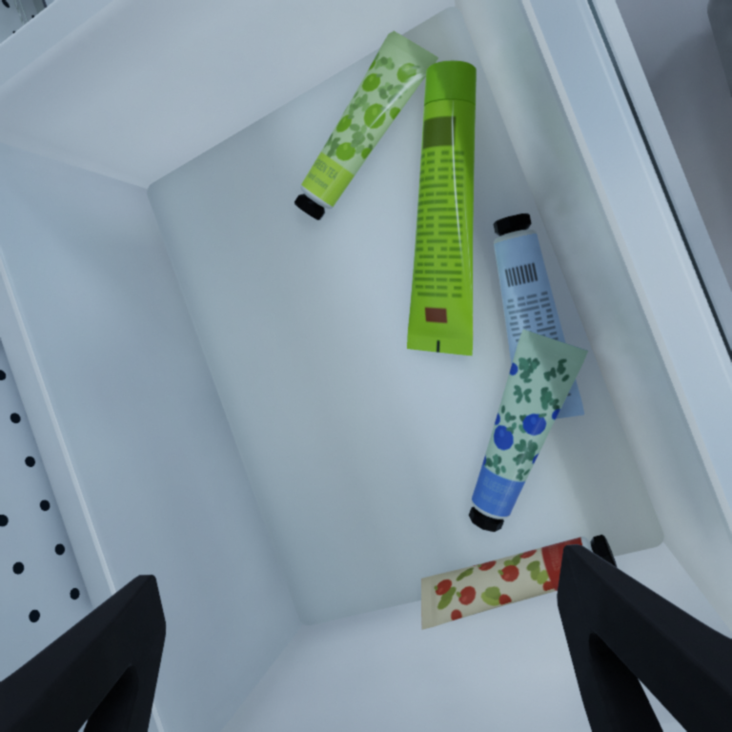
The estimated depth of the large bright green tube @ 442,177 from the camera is 13.2 in.
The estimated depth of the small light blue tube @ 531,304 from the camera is 13.0 in.
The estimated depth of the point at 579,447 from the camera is 13.7 in.
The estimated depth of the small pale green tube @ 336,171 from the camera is 14.3 in.
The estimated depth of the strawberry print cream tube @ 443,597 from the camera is 14.3 in.
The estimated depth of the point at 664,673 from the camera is 3.0 in.
